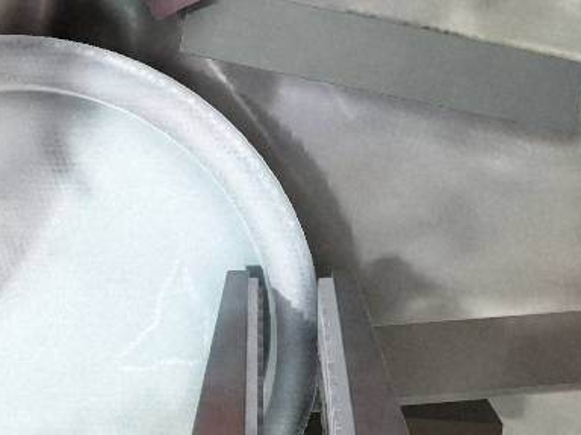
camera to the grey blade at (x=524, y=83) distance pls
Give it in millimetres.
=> about 187 millimetres
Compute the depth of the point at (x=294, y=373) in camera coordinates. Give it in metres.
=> about 0.172 metres
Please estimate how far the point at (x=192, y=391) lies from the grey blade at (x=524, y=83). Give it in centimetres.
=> about 10.8 centimetres
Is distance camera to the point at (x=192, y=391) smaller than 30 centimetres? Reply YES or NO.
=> YES
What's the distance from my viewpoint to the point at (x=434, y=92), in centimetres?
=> about 18.6 centimetres
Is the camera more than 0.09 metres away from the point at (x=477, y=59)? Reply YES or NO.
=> YES
